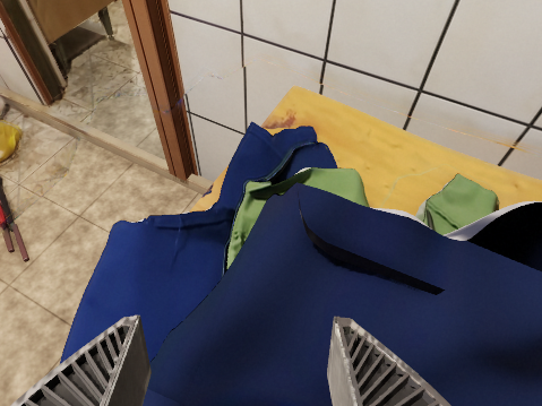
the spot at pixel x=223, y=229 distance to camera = 16.3 in
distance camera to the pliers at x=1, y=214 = 55.7 in
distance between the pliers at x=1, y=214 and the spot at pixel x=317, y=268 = 62.6 in
